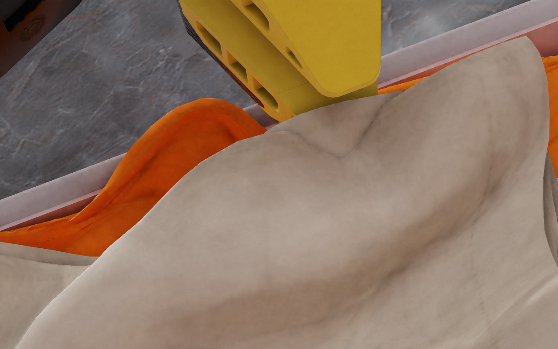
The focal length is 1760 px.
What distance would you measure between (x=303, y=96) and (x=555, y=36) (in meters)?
0.11

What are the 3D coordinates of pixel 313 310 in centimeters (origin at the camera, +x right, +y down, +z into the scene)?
(0.9, 3.5, 44.7)

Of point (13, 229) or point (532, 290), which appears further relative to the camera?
point (13, 229)

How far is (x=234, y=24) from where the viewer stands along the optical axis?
0.48 meters

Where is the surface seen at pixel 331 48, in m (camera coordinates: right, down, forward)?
(0.013, -0.031, 0.426)

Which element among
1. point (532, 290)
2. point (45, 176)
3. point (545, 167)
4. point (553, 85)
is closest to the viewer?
point (532, 290)

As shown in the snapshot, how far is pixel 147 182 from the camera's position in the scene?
1.749ft

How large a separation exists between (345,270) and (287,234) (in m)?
0.02

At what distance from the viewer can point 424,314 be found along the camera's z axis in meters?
0.45

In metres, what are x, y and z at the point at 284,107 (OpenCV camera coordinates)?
(0.001, -0.018, 0.477)

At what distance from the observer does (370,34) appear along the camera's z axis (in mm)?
426

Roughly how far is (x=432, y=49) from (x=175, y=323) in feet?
0.49

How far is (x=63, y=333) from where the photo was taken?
1.426 feet

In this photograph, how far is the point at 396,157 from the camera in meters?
0.45

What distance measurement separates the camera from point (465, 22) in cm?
67.6

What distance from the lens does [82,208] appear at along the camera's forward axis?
540 millimetres

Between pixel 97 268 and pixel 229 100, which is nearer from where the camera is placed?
pixel 97 268

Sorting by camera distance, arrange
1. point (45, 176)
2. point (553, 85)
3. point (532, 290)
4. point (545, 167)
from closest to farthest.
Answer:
point (532, 290) < point (545, 167) < point (553, 85) < point (45, 176)

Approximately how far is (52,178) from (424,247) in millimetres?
247

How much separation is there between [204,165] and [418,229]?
0.191 feet

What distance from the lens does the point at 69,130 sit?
2.238 ft

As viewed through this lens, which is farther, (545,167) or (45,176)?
(45,176)

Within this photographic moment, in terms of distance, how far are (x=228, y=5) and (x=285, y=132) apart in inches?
1.74
